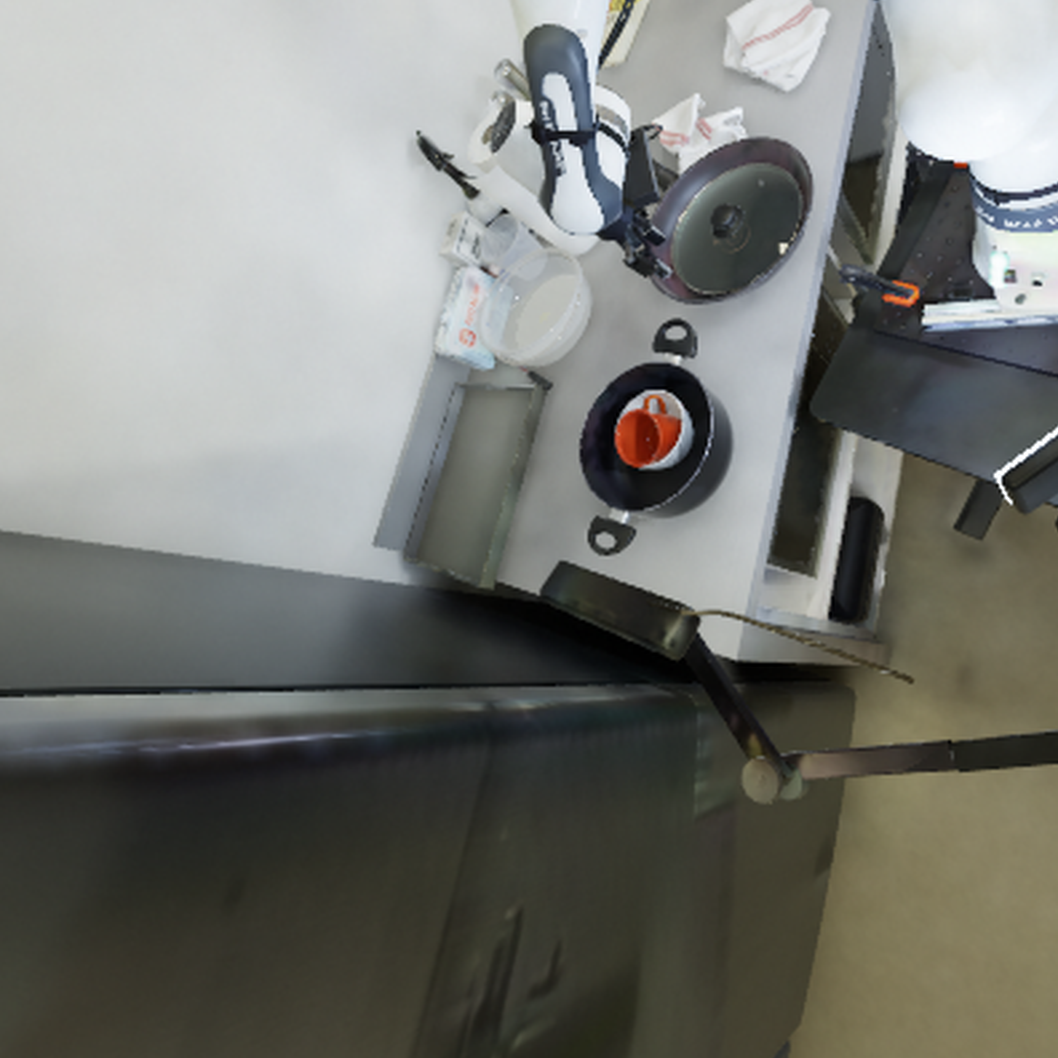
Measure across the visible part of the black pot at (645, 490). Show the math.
Real size ≈ 25.7 cm
Opposite edges: (610, 382), (684, 515)
Size in the image = √((684 − 610)² + (515 − 382)²) = 152 px
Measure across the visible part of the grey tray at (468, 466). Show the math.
Real size ≈ 42.2 cm
Opposite edges: (446, 576), (499, 384)
Size in the image = √((499 − 446)² + (576 − 384)²) = 199 px
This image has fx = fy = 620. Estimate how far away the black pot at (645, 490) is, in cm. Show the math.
Depth = focal length × real size ÷ size in the image = 620 × 25.7 ÷ 152 = 104.8 cm
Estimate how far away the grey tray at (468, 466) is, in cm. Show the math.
Depth = focal length × real size ÷ size in the image = 620 × 42.2 ÷ 199 = 131.5 cm
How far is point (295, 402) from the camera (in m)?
1.15
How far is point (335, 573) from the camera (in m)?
1.24
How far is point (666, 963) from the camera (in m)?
0.88
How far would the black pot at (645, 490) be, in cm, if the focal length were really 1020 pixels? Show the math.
Depth = focal length × real size ÷ size in the image = 1020 × 25.7 ÷ 152 = 172.5 cm
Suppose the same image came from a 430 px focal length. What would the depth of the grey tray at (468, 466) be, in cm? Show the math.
Depth = focal length × real size ÷ size in the image = 430 × 42.2 ÷ 199 = 91.2 cm
